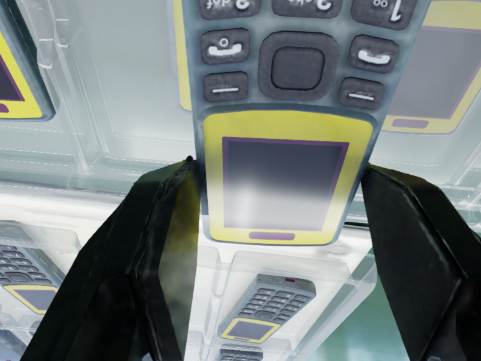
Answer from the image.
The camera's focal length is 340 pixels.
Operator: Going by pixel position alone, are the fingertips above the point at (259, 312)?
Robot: yes
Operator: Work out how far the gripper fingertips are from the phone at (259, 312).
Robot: 20.6 centimeters
